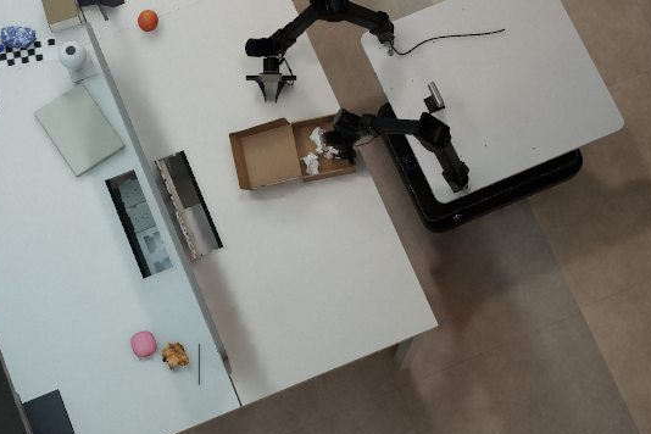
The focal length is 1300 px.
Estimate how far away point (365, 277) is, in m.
4.362
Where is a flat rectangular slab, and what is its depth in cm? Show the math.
Position in the image: (90, 131)
Opposite edges: (58, 97), (101, 163)
Apparent size = √((101 − 58)² + (163 − 97)²) = 79 px
Actual size ≈ 28.6 cm
Depth = focal length × actual size / apparent size = 1300 × 28.6 / 79 = 470.6 cm
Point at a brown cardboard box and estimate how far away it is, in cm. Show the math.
Position in the image: (256, 163)
Opposite edges: (286, 118), (297, 177)
Apparent size = √((297 − 286)² + (177 − 118)²) = 60 px
Actual size ≈ 20.9 cm
Depth = focal length × actual size / apparent size = 1300 × 20.9 / 60 = 452.8 cm
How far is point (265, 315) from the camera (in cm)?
432.6
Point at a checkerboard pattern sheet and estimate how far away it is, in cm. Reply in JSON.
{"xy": [49, 51], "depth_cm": 457.2}
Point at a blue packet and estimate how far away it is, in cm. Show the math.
Position in the image: (20, 33)
Opposite edges: (0, 35), (36, 39)
Apparent size = √((36 − 0)² + (39 − 35)²) = 36 px
Actual size ≈ 12.5 cm
Depth = focal length × actual size / apparent size = 1300 × 12.5 / 36 = 451.4 cm
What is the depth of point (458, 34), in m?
4.596
